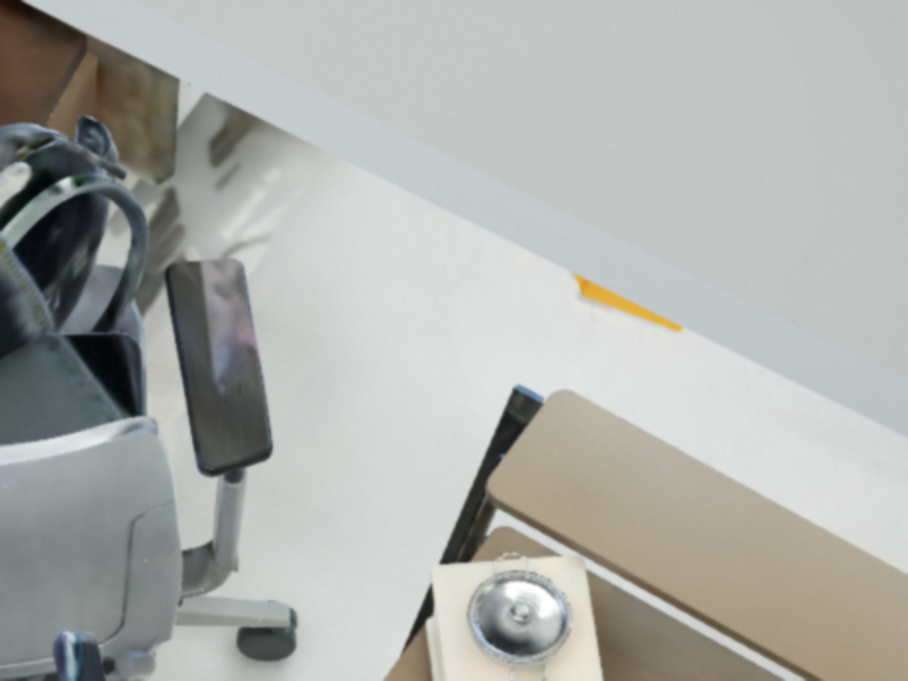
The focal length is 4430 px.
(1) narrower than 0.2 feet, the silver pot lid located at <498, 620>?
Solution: No
